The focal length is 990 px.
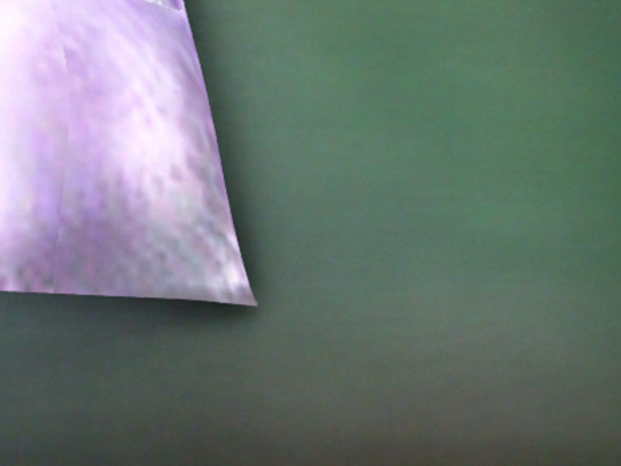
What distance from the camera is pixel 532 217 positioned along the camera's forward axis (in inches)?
10.57

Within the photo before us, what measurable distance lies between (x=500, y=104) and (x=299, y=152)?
0.058 m

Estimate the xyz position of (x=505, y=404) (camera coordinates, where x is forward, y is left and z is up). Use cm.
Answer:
(25.6, -5.1, -4.4)

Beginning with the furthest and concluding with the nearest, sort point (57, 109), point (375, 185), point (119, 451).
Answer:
point (375, 185), point (119, 451), point (57, 109)

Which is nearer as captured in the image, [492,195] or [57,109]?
[57,109]

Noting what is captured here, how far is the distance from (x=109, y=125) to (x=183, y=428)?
0.264 ft

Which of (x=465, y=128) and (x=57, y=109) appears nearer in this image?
(x=57, y=109)

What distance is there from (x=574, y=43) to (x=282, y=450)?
0.461 feet

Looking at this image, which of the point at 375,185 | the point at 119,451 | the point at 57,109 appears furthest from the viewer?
the point at 375,185

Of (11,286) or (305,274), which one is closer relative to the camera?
(11,286)

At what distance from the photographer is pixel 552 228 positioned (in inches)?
10.56

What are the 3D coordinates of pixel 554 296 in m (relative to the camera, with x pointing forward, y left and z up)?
(0.263, -0.065, -0.017)

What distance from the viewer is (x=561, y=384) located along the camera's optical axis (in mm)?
258

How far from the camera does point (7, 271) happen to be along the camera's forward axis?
21.7 centimetres

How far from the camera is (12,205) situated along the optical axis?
212mm

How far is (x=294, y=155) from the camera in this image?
27.0 centimetres

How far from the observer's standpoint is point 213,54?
276mm

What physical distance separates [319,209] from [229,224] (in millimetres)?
28

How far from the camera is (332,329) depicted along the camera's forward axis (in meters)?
0.259

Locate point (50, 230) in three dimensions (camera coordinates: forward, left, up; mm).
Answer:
(219, 57, 0)

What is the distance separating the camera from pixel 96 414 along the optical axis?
251 mm

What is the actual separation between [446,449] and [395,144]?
0.271 feet

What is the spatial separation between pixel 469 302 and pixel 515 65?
0.230ft
